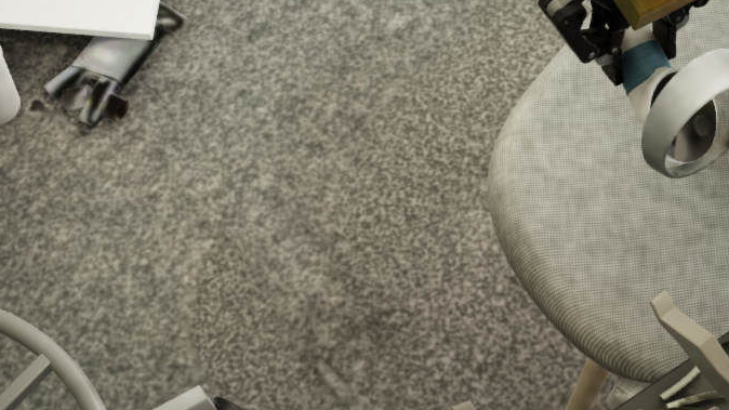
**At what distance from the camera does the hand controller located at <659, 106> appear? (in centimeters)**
It's about 103 cm away.

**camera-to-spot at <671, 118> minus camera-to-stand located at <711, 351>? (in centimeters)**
29 cm more distance.

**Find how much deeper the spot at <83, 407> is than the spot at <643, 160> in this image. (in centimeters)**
Just about 22 cm.

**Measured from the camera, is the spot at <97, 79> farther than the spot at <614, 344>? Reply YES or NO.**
YES

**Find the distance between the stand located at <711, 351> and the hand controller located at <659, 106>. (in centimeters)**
Straight line: 33 cm.

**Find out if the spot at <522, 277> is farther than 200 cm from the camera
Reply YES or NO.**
NO

